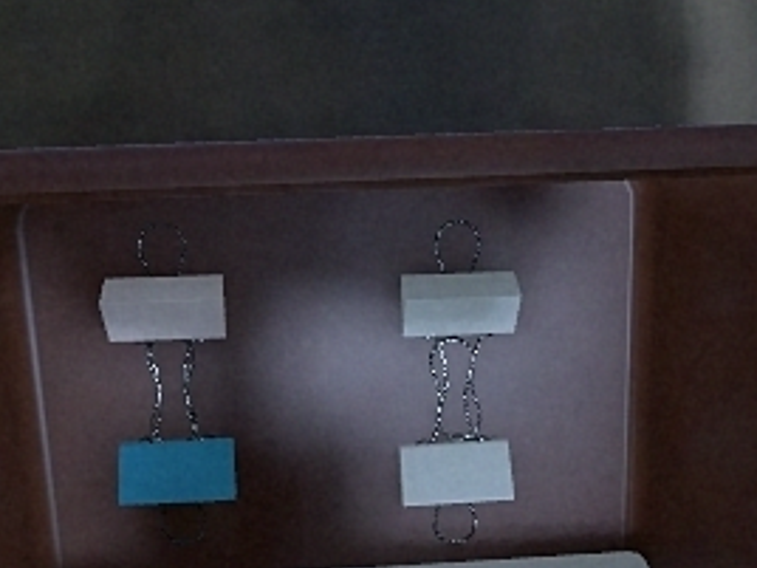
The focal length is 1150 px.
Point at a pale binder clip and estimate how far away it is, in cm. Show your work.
Pixel: (170, 315)
Endpoints: (134, 277), (220, 338)
Size in the image = √((220 − 134)² + (338 − 277)²) = 105 px
True size ≈ 1.8 cm
Distance = focal length × true size / size in the image = 1150 × 1.8 / 105 = 19.7 cm
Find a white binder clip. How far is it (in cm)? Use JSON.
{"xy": [487, 303], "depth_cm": 19.7}
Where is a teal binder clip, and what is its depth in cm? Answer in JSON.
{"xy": [145, 476], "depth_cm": 20.2}
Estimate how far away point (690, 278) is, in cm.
18.8
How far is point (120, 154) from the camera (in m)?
0.109
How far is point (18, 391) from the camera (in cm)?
19.9
